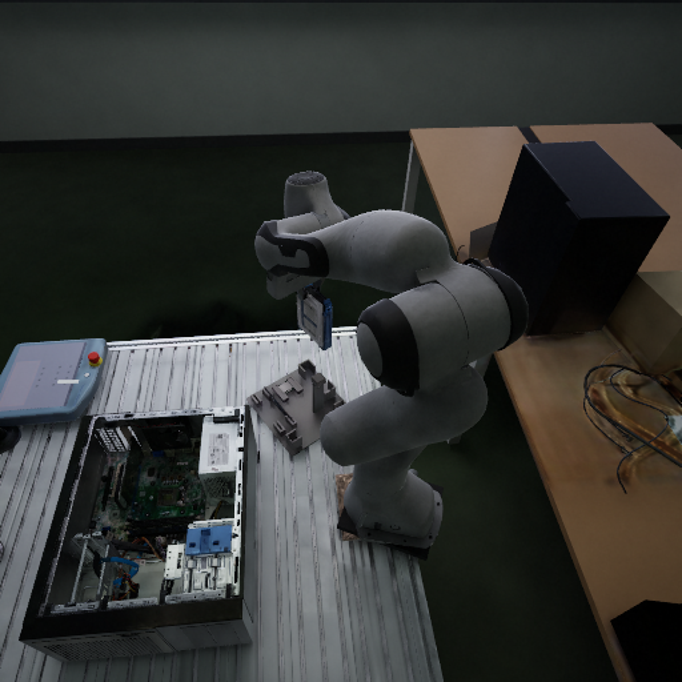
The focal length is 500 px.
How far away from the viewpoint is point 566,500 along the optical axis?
4.067 feet

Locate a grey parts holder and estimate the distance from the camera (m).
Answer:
(319, 396), 1.276 m

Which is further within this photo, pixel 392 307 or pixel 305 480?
pixel 305 480

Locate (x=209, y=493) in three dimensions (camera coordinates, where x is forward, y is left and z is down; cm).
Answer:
(109.8, 28.7, 33.4)

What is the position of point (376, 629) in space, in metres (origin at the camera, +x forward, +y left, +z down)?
(0.991, -0.070, 0.569)

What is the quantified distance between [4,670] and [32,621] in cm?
20.9

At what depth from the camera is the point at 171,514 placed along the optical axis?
3.669 ft

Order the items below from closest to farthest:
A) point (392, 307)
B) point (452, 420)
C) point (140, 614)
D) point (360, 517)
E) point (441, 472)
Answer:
point (392, 307)
point (452, 420)
point (140, 614)
point (360, 517)
point (441, 472)

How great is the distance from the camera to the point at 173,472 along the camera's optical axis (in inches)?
46.75

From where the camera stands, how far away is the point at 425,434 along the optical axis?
0.67 metres

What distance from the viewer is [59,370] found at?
1347mm

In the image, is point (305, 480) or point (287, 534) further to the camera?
point (305, 480)

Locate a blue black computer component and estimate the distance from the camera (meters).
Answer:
(316,304), 1.121 meters

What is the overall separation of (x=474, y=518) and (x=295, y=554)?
111.4 cm

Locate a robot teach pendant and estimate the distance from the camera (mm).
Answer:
[31,378], 1325 mm

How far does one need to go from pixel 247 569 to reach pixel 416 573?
0.37 metres

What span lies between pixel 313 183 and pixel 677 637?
3.434 feet

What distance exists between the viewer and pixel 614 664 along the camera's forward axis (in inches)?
40.11

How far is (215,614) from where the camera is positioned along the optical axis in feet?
2.77

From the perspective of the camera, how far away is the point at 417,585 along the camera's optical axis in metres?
1.05

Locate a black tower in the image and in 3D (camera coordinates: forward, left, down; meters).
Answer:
(605, 224), at (1.307, -0.689, -0.304)
